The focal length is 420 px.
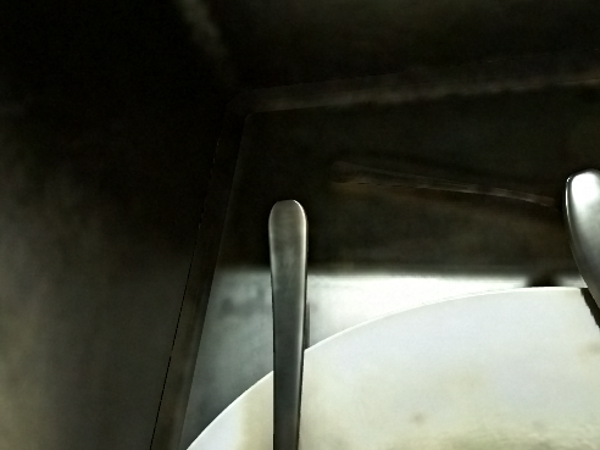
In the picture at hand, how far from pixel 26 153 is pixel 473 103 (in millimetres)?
167

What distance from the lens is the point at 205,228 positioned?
195 mm

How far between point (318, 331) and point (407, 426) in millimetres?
53

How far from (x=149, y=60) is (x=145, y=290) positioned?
3.26 inches

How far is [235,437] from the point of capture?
12.1 centimetres

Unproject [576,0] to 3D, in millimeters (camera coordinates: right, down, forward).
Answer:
(98, -74, 167)

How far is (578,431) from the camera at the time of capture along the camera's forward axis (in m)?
0.11

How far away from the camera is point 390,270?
16.5cm

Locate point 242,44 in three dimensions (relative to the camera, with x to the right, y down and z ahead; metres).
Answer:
(-0.024, -0.072, 0.204)

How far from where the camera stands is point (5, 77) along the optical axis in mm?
113

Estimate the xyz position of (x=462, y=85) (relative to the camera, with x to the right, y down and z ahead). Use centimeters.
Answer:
(7.2, -5.5, 19.8)

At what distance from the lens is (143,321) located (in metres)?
0.15

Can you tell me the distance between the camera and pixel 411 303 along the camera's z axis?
15.6cm

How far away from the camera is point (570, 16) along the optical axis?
0.563ft

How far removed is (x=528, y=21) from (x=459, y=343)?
128 millimetres

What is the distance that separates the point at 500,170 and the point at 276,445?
0.14 metres

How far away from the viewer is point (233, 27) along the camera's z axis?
0.649 feet
